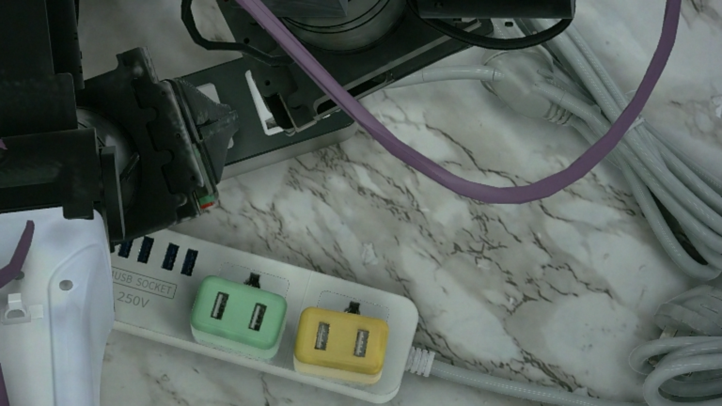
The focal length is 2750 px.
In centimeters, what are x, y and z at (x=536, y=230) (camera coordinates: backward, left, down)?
(-135.1, -8.6, 1.4)

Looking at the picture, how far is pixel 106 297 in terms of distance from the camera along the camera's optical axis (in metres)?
1.04

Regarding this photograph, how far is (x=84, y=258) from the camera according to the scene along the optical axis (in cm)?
102.0

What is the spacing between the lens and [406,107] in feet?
4.47

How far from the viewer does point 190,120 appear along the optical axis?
4.073 ft

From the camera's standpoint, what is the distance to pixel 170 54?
4.474ft

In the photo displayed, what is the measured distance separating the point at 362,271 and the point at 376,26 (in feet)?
0.86

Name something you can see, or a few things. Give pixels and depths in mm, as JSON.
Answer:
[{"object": "yellow plug", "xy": [358, 345], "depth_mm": 1260}, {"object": "green plug", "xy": [254, 314], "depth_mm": 1262}]

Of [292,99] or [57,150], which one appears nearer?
[57,150]

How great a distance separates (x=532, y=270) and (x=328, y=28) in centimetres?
30.0

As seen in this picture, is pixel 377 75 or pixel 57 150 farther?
pixel 377 75

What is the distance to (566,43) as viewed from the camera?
1.32 m

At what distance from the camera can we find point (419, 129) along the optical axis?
4.461 ft

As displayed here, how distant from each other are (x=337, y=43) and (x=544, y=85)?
9.51 inches

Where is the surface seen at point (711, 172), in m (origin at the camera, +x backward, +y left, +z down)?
(-1.352, -0.172, -0.015)

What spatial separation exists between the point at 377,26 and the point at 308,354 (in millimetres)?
209

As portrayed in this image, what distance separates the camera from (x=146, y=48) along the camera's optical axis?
123.5 centimetres

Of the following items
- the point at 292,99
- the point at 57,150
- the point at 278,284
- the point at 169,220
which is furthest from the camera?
the point at 278,284
